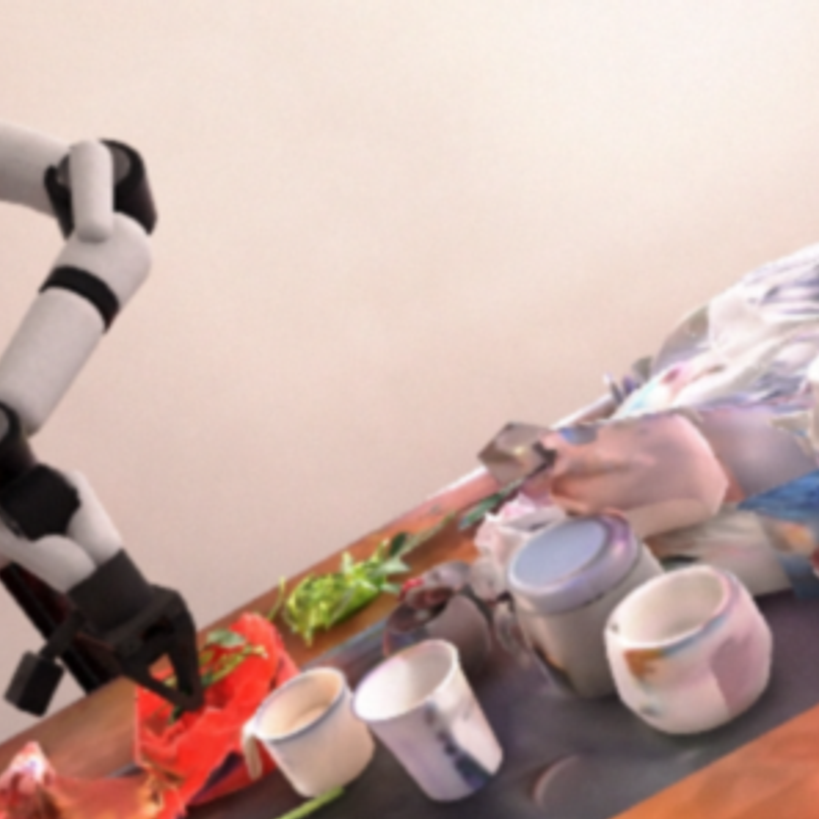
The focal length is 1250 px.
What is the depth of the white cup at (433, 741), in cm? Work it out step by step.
Actual size ≈ 10.6 cm
Edge pixels: (391, 656), (461, 796)
Size in the image = sqrt((461 - 391)^2 + (796 - 656)^2) = 157 px
Distance from the camera = focal length * actual size / size in the image = 1250 * 10.6 / 157 = 84.4 cm
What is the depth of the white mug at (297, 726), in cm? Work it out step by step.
Actual size ≈ 8.9 cm
Edge pixels: (280, 686), (325, 791)
Size in the image = sqrt((325 - 280)^2 + (791 - 686)^2) = 114 px
Distance from the camera = focal length * actual size / size in the image = 1250 * 8.9 / 114 = 97.6 cm
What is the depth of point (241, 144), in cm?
258.4
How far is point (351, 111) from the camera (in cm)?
259.4
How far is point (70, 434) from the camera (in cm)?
273.9
